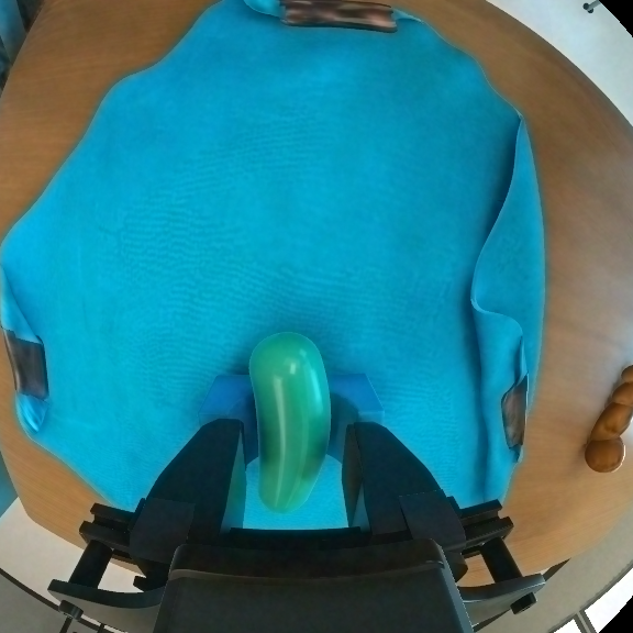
**Report the horizontal and vertical correction that brings the gripper in line with the spot at pixel (221, 206).**
Left 2.6 cm, up 7.4 cm

**Left or right of the gripper: the spot at pixel (377, 19)?**
Right

**tool tip to the spot at pixel (107, 214), distance please**
11.0 cm

**How far ahead of the fingertips, along the approach axis, is the spot at pixel (377, 19)?**
3.0 cm

**What is the depth gap between the gripper fingertips and the spot at pixel (221, 206), along the approach direction only?**
3.0 cm

